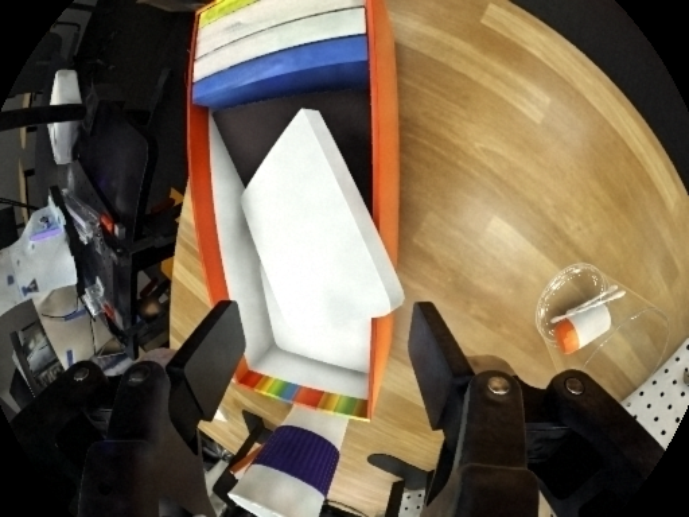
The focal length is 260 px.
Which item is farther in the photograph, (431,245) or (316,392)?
(431,245)

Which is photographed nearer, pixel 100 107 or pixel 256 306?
pixel 256 306

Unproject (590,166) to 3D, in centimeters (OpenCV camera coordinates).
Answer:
(19.4, -7.3, 12.8)

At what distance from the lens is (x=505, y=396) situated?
0.037 meters

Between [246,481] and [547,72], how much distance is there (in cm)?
42.3

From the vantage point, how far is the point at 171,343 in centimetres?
36.6

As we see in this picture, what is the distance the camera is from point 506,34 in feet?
0.377

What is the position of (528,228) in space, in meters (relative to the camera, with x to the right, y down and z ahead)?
(0.141, -0.023, 0.163)

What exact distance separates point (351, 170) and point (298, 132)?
2.00 inches

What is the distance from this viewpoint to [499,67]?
12.9 centimetres

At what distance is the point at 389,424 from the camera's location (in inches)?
10.72

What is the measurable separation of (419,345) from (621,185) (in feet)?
0.761

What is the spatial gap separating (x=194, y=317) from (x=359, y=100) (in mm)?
335

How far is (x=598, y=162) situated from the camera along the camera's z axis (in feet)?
0.406

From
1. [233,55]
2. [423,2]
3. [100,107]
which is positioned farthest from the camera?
[100,107]

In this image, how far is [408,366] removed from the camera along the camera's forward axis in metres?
0.234

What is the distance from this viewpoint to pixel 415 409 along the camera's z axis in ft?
0.827
